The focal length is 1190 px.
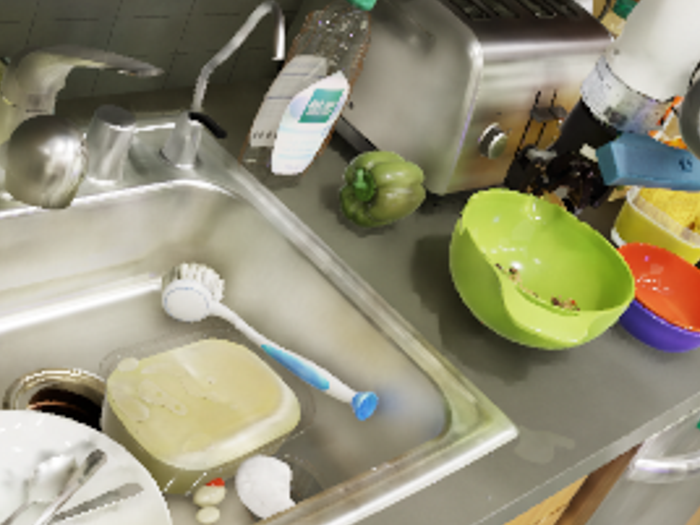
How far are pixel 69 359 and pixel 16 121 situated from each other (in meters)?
0.239

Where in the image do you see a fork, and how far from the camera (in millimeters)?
(95, 463), 977 millimeters

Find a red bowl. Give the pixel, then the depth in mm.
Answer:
[654,272], 1356 mm

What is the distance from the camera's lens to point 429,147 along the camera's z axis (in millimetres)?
1261

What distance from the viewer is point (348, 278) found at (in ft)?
3.766

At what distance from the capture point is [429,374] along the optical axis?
3.547ft

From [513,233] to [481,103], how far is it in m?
0.142

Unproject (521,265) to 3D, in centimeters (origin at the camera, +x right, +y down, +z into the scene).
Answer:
(18.1, 0.3, 126.2)

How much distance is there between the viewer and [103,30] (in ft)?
3.900

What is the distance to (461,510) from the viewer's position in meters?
0.957

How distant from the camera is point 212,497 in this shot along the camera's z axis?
1.024 meters

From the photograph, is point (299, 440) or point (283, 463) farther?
point (299, 440)

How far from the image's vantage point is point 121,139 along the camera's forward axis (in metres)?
1.094

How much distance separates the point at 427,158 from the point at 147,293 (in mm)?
328

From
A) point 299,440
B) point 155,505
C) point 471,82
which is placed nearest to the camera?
point 155,505

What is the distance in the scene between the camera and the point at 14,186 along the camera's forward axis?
2.644 feet

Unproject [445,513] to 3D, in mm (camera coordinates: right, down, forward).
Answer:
(75, 198, 947)

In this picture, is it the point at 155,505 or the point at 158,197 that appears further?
the point at 158,197

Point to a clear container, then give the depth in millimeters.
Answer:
(186,395), 1068 millimeters

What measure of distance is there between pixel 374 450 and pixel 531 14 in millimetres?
536
